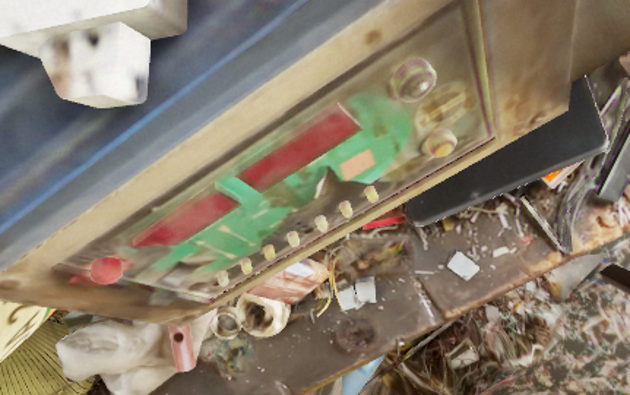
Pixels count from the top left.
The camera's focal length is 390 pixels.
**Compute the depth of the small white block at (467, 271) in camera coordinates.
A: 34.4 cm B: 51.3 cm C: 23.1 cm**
A

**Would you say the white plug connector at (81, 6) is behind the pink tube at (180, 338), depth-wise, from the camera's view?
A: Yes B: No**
B

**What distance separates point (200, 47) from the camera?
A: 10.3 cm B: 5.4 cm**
A

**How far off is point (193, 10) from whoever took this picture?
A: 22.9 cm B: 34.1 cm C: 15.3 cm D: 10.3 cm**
D

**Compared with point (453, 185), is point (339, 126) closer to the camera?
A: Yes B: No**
A

